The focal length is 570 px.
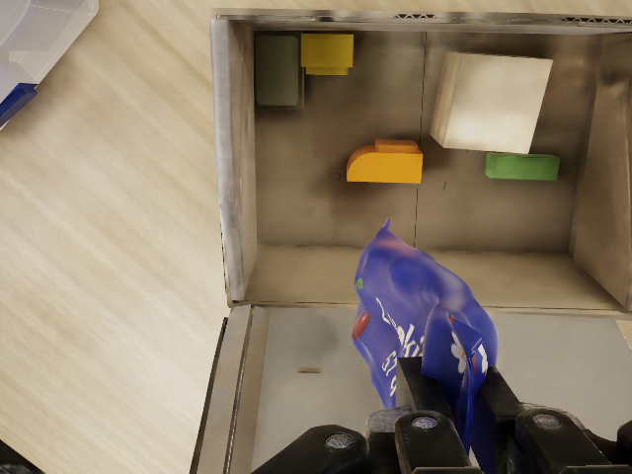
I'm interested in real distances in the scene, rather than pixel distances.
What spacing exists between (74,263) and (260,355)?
8.69 inches

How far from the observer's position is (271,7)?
38.1 cm

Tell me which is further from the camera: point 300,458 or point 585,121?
point 585,121

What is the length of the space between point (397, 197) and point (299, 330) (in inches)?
5.69

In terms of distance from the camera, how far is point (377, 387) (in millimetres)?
197

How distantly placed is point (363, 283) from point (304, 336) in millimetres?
105

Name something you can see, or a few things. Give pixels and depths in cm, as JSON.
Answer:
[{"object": "green block", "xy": [544, 162], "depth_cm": 38.2}, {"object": "cube", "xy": [494, 88], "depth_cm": 33.5}, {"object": "rounded orange brick", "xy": [368, 168], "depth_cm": 37.2}, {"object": "yellow brick", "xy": [334, 46], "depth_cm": 35.0}]

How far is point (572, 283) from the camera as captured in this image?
362 millimetres

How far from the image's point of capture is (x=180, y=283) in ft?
1.455

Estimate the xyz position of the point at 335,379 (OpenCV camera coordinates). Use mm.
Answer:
(9, 70, 282)

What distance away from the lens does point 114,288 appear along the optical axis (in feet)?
1.467

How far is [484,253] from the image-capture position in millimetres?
417

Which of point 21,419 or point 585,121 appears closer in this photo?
point 585,121

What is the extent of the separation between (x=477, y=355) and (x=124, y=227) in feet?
1.153

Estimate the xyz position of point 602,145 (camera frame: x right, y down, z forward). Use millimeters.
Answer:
(174, -55, 349)

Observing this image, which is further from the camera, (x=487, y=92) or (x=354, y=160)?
(x=354, y=160)

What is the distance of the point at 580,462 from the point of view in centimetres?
10.1

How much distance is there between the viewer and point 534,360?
0.967 ft
